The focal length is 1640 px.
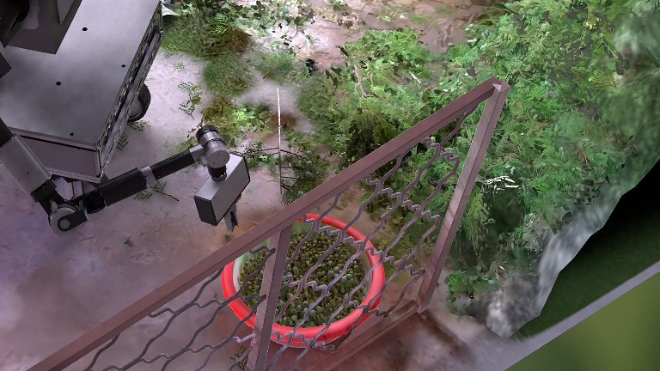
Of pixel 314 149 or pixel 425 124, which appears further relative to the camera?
pixel 314 149

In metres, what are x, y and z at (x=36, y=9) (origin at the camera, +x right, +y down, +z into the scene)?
(-0.629, -0.377, 3.518)

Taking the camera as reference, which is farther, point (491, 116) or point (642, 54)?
point (642, 54)

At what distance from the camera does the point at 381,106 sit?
423.3 cm

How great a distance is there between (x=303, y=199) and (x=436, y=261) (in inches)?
29.94

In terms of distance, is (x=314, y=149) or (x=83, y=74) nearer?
(x=83, y=74)

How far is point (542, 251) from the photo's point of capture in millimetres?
3852

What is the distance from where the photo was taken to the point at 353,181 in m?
3.09

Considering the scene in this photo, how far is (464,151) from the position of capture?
13.402ft

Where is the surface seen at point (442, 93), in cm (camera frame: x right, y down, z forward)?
(28.5, -23.5, 416.8)

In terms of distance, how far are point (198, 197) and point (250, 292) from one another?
0.30 meters

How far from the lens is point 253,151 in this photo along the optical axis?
13.745 ft

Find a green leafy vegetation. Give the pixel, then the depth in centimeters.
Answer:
[355,100], 426.4 centimeters

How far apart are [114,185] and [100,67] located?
1.396 feet

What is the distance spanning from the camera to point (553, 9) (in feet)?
13.38

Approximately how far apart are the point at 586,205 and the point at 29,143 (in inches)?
50.67

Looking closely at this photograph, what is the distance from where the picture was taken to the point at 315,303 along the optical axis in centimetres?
345.0

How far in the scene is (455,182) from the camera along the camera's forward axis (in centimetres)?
401.9

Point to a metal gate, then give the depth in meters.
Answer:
(167, 292), 2.892 meters
